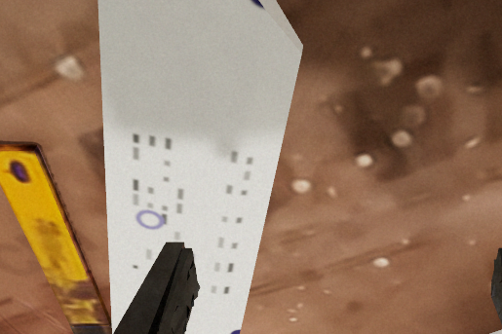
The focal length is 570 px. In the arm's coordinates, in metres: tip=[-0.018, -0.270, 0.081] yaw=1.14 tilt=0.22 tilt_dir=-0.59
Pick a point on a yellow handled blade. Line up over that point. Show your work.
Yellow handled blade: pixel (61, 246)
Spot straight below the gripper: (348, 82)
Gap right in the image ≈ -0.131 m
Gap up in the image ≈ -0.087 m
Image right, in the arm's axes = (cos(yaw), sin(yaw)) = (cos(1.14), sin(1.14)) = (0.418, 0.909)
Image up, in the arm's axes = (-sin(yaw), cos(yaw)) = (-0.909, 0.418)
Move = gap right × image right + gap up × image up = -0.131 × (0.418, 0.909) + (-0.087) × (-0.909, 0.418) = (0.024, -0.155) m
New position = tip + move = (-0.018, -0.270) + (0.024, -0.155) = (0.006, -0.425) m
Length of the move = √(0.024² + (-0.155)²) = 0.157 m
Lined up to begin with (within 0.02 m)? 0.157 ≥ 0.02, so no
